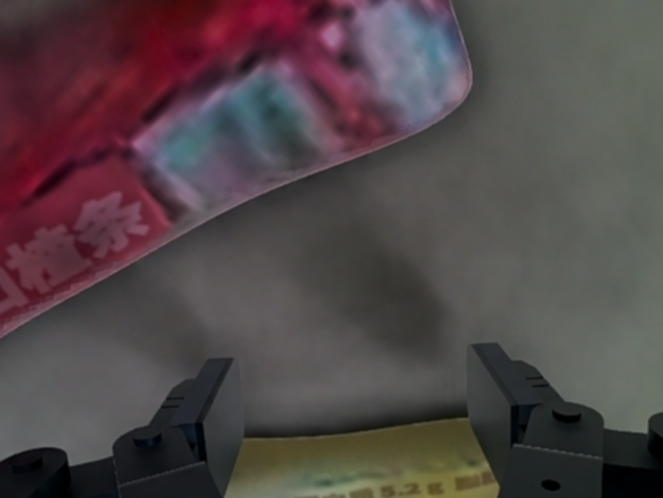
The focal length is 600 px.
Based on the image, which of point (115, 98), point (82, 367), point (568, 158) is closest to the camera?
point (115, 98)

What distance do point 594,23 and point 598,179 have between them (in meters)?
0.04

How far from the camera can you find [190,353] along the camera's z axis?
16.3 centimetres

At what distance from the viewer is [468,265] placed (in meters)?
0.15

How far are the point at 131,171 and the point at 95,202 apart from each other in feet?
0.04

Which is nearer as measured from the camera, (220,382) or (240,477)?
(220,382)

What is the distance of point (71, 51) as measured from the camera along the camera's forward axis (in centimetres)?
12.1

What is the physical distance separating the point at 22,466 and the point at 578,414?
0.303 feet

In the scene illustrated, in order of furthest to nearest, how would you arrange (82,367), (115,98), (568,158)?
(82,367) → (568,158) → (115,98)

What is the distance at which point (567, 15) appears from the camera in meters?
0.13

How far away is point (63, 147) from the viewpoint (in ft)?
0.42

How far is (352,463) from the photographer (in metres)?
0.16

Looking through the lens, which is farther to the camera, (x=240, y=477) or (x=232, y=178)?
(x=240, y=477)

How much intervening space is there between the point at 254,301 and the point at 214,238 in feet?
0.07

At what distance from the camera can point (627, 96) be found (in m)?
0.14

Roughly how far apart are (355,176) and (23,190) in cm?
7.4

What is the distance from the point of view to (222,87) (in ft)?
0.40

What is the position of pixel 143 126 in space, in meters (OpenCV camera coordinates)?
(-0.039, -0.025, 0.125)

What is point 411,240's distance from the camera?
6.00 inches

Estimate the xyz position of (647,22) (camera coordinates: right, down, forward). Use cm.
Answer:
(7.2, -5.1, 13.5)

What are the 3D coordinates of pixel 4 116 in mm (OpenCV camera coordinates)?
(-67, -27, 125)

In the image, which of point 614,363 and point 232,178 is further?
point 614,363
